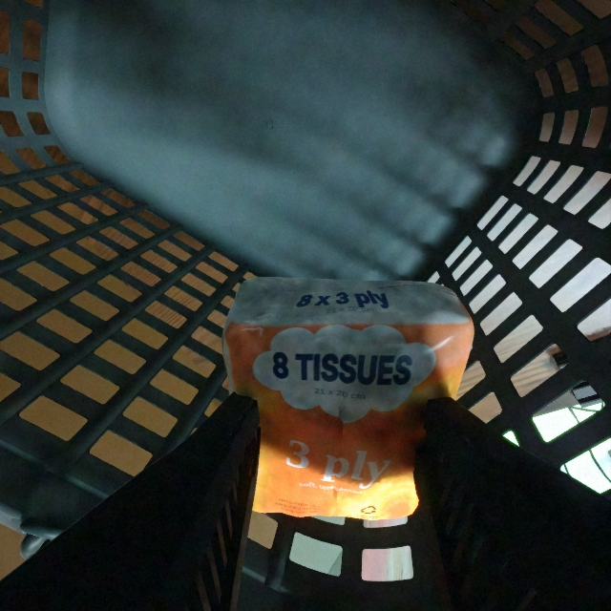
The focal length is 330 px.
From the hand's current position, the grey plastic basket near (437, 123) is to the right.
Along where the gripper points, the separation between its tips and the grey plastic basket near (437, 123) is 213 millimeters.
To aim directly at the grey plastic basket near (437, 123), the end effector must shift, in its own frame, up.
